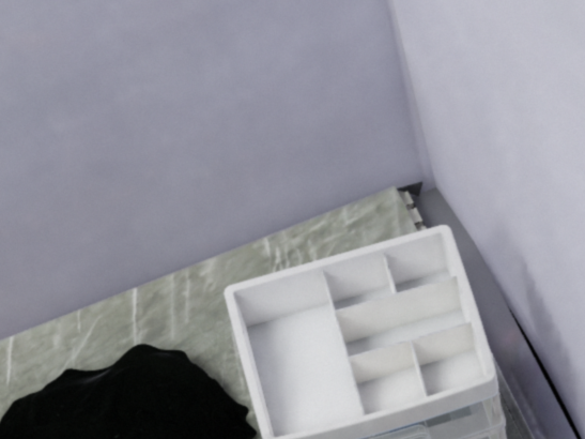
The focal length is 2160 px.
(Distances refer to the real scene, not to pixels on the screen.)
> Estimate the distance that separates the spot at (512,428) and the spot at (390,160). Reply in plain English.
They're about 0.37 m apart.
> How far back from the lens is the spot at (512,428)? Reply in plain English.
The camera is 2.30 m from the spot at (512,428).
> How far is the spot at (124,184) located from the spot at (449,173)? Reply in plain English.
About 0.37 m, straight-line.
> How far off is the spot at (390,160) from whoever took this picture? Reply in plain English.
The camera is 2.48 m from the spot at (390,160).
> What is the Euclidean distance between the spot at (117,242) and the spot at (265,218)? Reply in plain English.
They're about 0.18 m apart.
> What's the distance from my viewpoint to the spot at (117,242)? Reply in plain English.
I'd say 2.43 m.
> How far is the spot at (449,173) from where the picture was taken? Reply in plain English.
Approximately 2.43 m.
